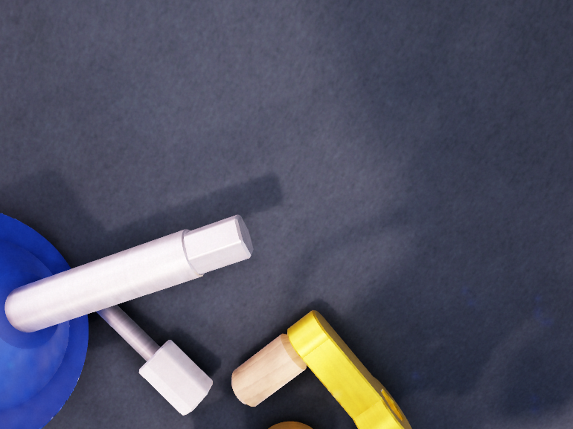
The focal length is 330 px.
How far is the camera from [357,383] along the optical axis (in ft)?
0.34

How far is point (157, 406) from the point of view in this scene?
121mm

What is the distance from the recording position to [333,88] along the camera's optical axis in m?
0.11

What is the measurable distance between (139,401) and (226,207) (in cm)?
8.2

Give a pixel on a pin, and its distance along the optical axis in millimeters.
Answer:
[163,360], 105 millimeters

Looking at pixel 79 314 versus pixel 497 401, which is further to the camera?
pixel 497 401

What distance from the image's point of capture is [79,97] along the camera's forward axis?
0.10m

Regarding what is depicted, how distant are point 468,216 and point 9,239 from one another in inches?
5.64

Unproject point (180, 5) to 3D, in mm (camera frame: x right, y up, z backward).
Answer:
(-32, 62, -102)

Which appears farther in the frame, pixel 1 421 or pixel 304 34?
pixel 304 34

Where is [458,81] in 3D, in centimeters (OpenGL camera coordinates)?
(5.4, 4.1, -10.8)

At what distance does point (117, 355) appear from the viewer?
117mm

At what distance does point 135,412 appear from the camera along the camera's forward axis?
4.76 inches

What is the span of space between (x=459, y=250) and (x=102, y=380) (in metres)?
0.14

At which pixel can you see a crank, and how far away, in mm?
(375, 426), 102 mm

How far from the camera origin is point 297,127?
109mm

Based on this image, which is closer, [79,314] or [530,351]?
[79,314]

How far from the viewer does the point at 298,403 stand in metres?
0.12

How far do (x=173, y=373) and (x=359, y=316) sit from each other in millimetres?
67
